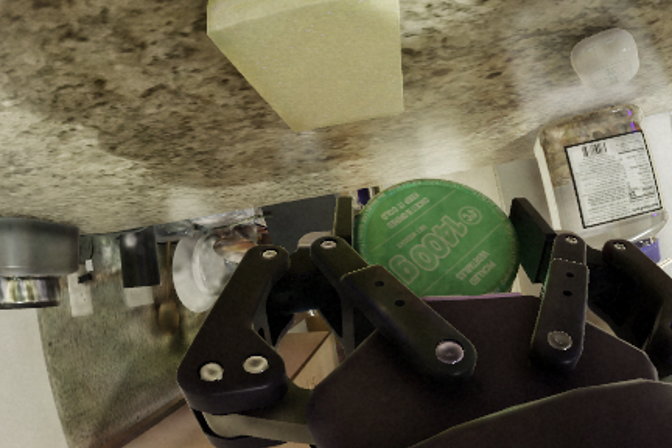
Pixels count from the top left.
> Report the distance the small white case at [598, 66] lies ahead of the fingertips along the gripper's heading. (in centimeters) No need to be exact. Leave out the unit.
5
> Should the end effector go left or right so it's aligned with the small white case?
right
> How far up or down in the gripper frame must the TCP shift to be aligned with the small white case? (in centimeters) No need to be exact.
up 7
